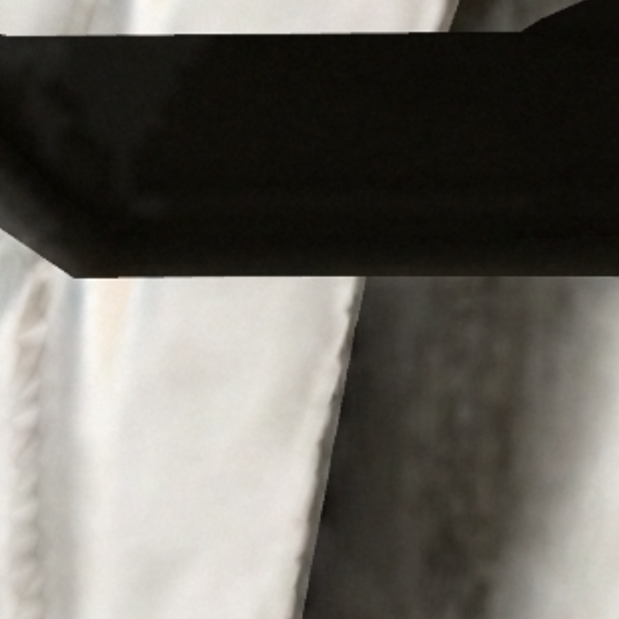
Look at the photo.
### Where along the depth axis is the spot at pixel 333,35, counting from the camera, in cm?
2.1 centimetres

### Is the spot at pixel 563,399 less than 21 centimetres away from where the picture was taken? (Y/N)
Y

### Out of the spot at pixel 305,553 and the spot at pixel 301,161, which is closer in?
the spot at pixel 301,161

### From the camera, how far is the spot at pixel 537,309, in cm?
9.7 centimetres

### Need depth of the spot at pixel 387,447 from the camera. Answer in cm.
9.7 centimetres

### Compute the norm of the vector from the spot at pixel 301,161 to the spot at pixel 123,541. Answer in cm.
6.0 centimetres

### please estimate depth for the spot at pixel 123,541
Answer in cm.
7.8 centimetres

### From the spot at pixel 333,35, how far is the spot at pixel 537,309, in cm?
7.8 centimetres

